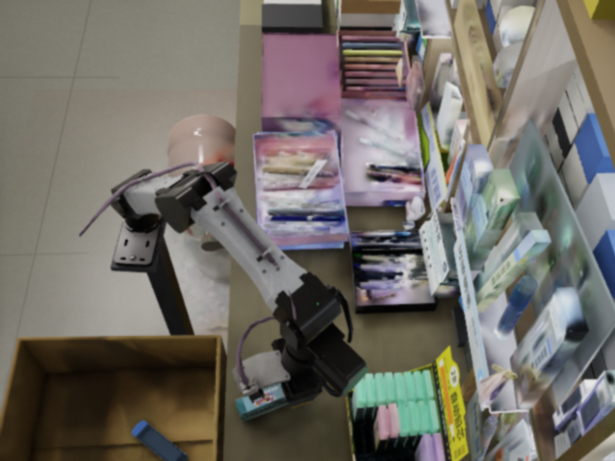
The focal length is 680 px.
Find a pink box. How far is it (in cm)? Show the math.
Pixel: (303, 70)
Edge pixels: (261, 88), (340, 90)
Apparent size = sqrt((340 - 261)**2 + (90 - 88)**2) = 79 px
True size ~ 16.6 cm
Distance = focal length * true size / apparent size = 680 * 16.6 / 79 = 142.9 cm
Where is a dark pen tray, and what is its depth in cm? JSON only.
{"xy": [402, 301], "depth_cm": 126.4}
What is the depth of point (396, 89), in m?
1.512
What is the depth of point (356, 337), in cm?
123.2
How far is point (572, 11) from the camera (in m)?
0.688
